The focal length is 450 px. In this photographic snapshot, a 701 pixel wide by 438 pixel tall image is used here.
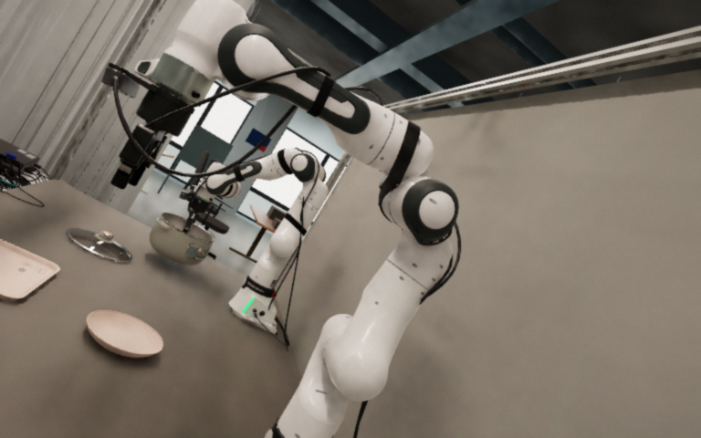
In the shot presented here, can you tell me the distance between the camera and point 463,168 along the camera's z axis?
4.680 ft

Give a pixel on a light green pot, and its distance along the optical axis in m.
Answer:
[165,239], 1.833 m

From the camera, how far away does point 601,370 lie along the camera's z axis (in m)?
0.706

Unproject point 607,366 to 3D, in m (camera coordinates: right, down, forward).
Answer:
(0.401, 0.230, 0.702)

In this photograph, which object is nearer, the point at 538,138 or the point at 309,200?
the point at 538,138

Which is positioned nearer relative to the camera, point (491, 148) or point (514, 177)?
point (514, 177)

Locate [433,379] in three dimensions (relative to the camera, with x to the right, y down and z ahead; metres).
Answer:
(0.190, 0.369, 1.036)

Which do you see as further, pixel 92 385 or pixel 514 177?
pixel 514 177

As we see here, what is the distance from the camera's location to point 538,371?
0.803 m

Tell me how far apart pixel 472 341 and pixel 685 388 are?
431 mm

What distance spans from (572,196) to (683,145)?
0.707 ft

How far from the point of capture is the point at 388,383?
117.7 cm

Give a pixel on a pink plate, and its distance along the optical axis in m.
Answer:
(117, 326), 1.222 m

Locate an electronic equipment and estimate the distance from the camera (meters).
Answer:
[15,160], 1.962 meters

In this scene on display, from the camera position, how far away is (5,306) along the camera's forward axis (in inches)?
41.00

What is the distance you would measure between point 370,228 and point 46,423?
49.50 inches

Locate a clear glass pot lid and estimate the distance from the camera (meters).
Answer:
[117, 251], 1.701 meters

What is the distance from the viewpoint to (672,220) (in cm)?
73.4

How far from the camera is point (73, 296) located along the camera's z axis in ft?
4.133

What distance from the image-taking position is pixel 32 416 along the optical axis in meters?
0.789

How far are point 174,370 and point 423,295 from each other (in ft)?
2.406
